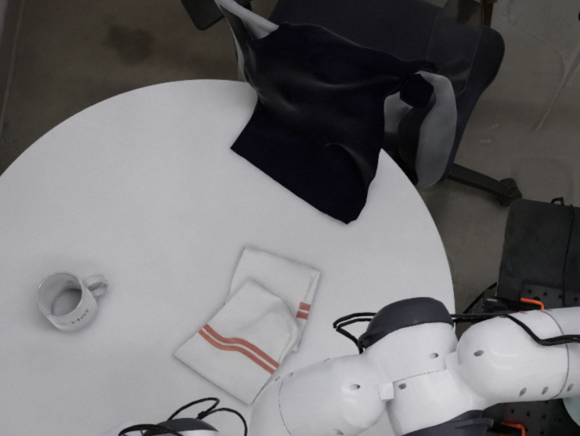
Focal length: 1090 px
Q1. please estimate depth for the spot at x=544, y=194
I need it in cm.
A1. 277 centimetres.

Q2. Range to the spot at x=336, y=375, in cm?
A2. 132 centimetres.

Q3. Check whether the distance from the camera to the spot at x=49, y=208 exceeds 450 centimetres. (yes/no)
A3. No.

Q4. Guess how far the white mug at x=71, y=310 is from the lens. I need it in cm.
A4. 193 centimetres.

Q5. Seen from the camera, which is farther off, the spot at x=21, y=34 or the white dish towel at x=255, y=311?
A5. The spot at x=21, y=34.

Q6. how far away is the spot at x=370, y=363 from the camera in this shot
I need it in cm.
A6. 135 centimetres.

